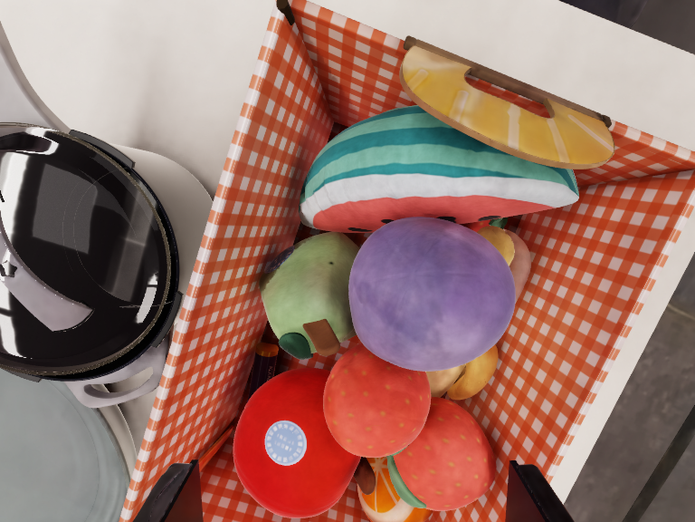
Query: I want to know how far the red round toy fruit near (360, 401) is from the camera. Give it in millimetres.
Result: It's roughly 168 millimetres from the lens.
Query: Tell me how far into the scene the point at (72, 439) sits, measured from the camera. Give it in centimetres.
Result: It's roughly 27.7 centimetres from the lens.
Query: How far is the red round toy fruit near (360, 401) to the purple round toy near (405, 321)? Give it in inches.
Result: Around 1.9 inches.
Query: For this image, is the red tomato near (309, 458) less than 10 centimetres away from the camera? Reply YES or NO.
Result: NO.
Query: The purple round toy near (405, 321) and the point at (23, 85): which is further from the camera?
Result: The point at (23, 85), by depth.
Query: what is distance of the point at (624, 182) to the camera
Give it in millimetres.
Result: Approximately 185 millimetres.
